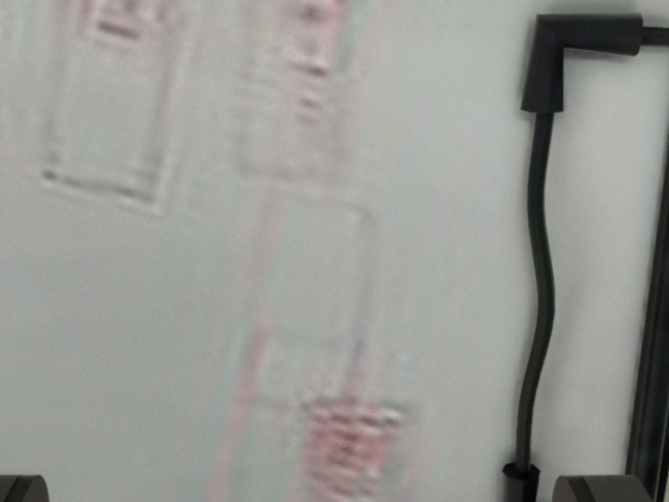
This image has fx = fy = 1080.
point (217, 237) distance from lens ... 18.4 cm
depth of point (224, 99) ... 17.7 cm
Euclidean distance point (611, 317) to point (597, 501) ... 9.9 cm
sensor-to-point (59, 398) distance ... 19.3 cm
